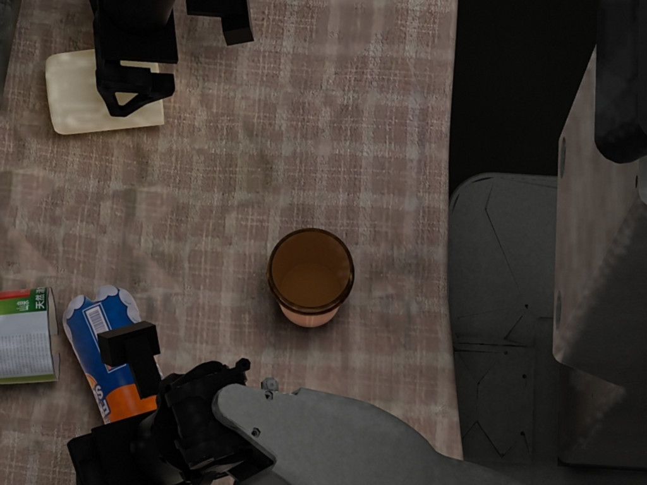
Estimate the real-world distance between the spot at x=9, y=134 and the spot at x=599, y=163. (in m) It comes to 0.73 m.
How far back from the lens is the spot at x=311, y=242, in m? Somewhere near 1.88 m.
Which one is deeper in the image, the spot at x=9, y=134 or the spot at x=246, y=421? The spot at x=9, y=134 is the more distant one.
